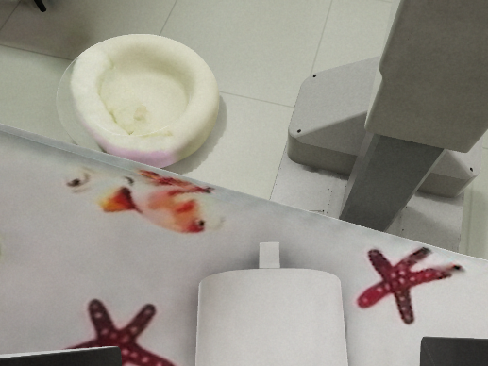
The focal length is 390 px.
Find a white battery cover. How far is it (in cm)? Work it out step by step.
Pixel: (260, 331)
Edge pixels: (196, 347), (346, 347)
Apparent span = 346 - 196 = 150 px
Actual span ≈ 4.6 cm
Depth = focal length · actual span / apparent span = 390 · 4.6 / 150 = 12.0 cm
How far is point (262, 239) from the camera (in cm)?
14.3
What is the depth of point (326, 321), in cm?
12.0
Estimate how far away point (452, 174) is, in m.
0.945
